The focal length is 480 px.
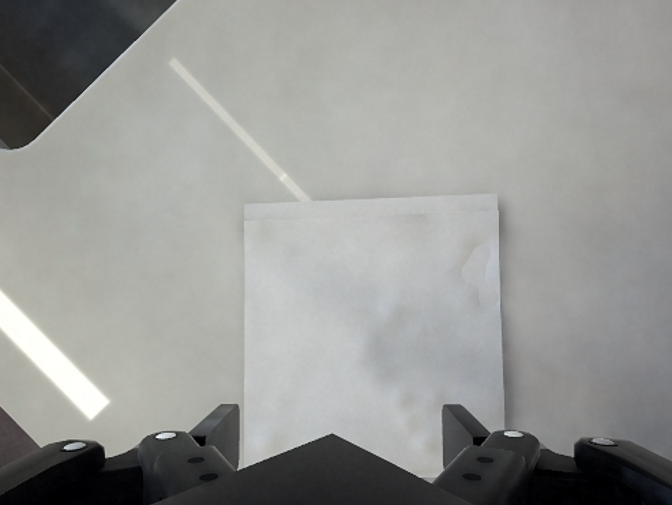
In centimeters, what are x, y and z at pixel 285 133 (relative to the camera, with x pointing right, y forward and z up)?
(-2.4, 23.6, 5.7)

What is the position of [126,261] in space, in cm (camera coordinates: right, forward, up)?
(-10.1, 23.4, -0.5)

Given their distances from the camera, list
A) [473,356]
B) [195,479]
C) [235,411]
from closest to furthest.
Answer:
[195,479] < [235,411] < [473,356]

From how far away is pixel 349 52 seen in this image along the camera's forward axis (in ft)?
0.780

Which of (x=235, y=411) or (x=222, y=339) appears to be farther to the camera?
(x=222, y=339)

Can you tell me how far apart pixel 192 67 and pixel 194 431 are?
0.181 metres

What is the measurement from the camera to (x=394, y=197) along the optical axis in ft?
0.766

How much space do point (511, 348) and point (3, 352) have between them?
0.246 m

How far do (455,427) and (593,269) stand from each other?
0.137 m

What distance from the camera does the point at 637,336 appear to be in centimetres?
22.8

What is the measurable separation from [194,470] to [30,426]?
0.651 ft

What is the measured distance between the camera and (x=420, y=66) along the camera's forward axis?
9.32 inches

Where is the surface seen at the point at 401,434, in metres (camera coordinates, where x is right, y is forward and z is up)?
(0.031, 0.225, -0.088)

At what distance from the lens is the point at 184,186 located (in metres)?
0.235

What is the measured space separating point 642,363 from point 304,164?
0.190m

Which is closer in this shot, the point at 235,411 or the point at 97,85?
the point at 235,411

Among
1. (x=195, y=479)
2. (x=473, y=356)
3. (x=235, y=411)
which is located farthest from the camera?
(x=473, y=356)

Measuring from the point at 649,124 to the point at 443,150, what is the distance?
100 mm

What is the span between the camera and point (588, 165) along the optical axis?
233 millimetres

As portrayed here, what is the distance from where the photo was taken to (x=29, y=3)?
420mm

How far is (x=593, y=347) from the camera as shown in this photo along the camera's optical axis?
228mm

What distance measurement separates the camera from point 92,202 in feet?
0.774
